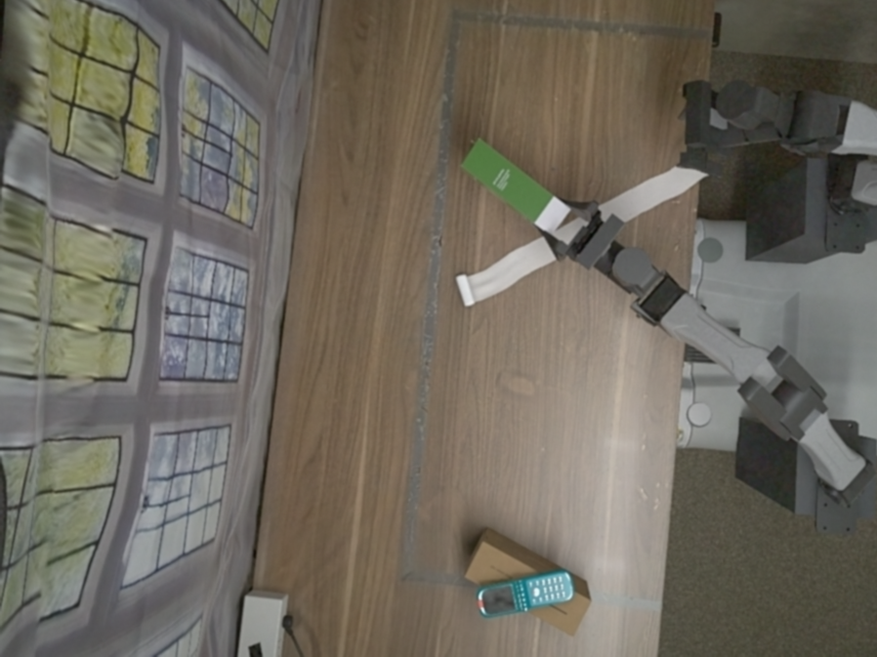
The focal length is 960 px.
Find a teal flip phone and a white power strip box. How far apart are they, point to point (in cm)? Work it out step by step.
Teal flip phone: at (509, 602), depth ≈ 155.1 cm
White power strip box: at (260, 640), depth ≈ 167.8 cm
Difference in the image plane ≈ 44.6 cm
Depth difference = 167.8 − 155.1 = 12.7 cm
Distance = √(difference in the image plane² + depth difference²) = √(44.6² + 12.7²) = 46.4 cm
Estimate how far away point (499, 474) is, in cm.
172.9
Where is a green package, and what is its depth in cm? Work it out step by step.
Pixel: (491, 169)
Edge pixels: (469, 153), (559, 223)
Size in the image = √((559 − 469)² + (223 − 153)²) = 114 px
Actual size ≈ 18.9 cm
Depth = focal length × actual size / size in the image = 960 × 18.9 / 114 = 159.2 cm
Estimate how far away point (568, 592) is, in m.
1.553
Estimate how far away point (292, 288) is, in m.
1.768
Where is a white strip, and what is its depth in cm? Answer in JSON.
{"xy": [483, 287], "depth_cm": 175.0}
